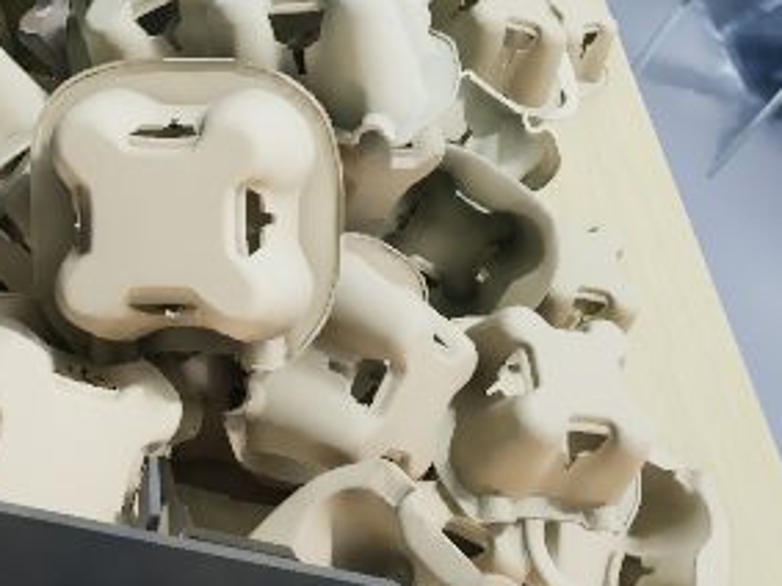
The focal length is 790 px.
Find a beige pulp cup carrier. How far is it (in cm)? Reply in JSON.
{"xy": [147, 219], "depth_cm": 23.1}
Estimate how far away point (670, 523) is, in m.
0.40
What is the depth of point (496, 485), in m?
0.33
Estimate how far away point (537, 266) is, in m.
0.40
